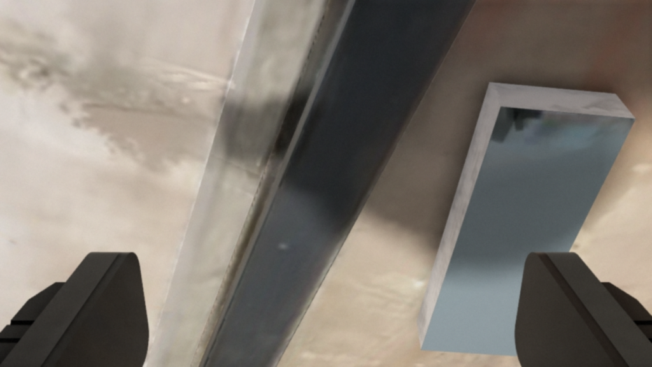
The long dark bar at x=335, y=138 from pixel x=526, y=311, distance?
11.3cm
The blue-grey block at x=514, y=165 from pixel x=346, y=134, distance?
7.1cm
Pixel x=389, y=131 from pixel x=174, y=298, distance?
15.9cm
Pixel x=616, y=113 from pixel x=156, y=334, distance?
24.9cm
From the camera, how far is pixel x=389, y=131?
19.6cm
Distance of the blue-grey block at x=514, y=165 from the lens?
22.2cm
